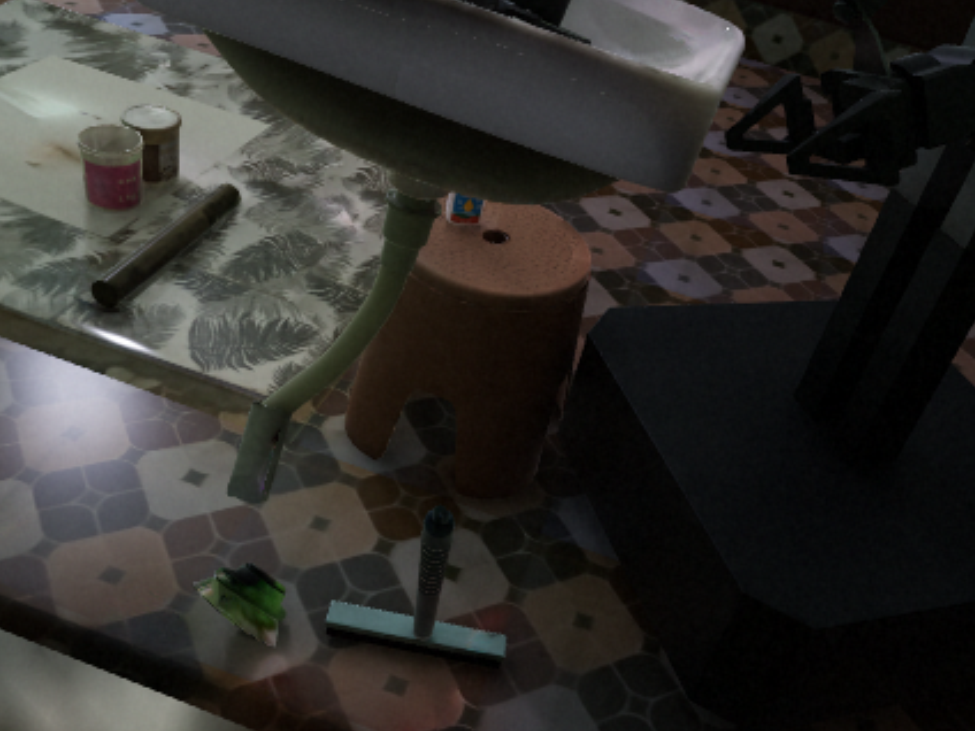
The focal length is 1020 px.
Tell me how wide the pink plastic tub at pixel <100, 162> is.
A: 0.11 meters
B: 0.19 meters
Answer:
A: 0.11 meters
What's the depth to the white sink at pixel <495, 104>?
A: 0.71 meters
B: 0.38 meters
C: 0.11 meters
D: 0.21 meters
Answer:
A: 0.71 meters
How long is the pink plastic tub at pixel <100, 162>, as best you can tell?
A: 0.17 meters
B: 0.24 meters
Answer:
A: 0.17 meters
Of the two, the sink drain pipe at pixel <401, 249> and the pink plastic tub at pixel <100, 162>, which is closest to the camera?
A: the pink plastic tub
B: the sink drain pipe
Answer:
B: the sink drain pipe
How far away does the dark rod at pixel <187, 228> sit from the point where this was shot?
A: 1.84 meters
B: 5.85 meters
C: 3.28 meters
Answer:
A: 1.84 meters
